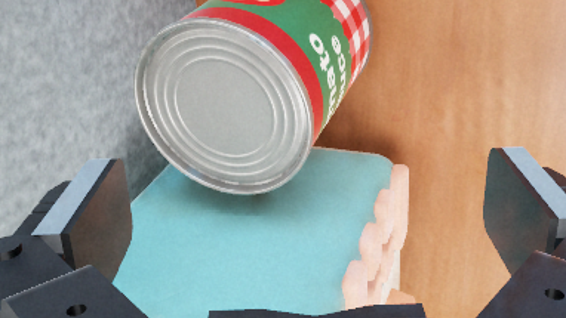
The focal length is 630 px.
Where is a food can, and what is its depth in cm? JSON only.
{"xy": [288, 62], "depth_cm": 19.6}
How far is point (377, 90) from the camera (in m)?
0.284
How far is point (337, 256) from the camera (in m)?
0.221
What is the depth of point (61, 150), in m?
0.220
